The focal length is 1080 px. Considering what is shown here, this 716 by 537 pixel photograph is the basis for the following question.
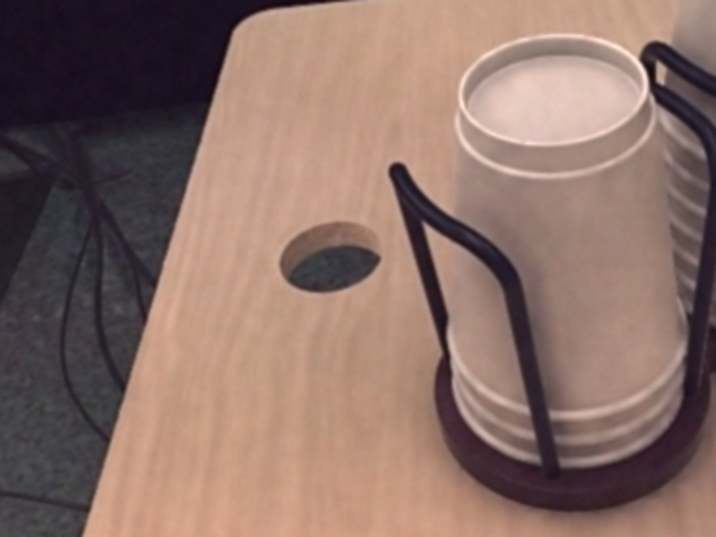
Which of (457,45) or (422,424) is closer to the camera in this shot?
(422,424)

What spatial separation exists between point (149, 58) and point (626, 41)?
4.226ft

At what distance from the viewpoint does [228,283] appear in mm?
525

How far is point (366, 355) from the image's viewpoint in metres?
0.475

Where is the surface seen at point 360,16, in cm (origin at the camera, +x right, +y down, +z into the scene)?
(0.2, -16.2, 69.2)

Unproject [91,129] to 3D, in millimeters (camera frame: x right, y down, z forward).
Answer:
(-452, -235, 1843)

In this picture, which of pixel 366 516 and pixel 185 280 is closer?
pixel 366 516

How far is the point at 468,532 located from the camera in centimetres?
40.2

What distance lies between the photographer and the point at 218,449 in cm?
45.1

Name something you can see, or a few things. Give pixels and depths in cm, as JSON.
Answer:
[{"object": "cup holder", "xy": [588, 491], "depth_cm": 38.9}]

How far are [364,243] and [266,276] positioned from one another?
5.6 centimetres

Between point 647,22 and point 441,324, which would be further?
point 647,22

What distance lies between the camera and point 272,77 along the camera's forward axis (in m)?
0.655

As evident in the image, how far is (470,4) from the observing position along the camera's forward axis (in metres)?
0.680

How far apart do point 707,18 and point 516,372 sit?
135 mm

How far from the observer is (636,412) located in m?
0.385

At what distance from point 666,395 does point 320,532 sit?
13.9 cm

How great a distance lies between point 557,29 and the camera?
2.106 feet
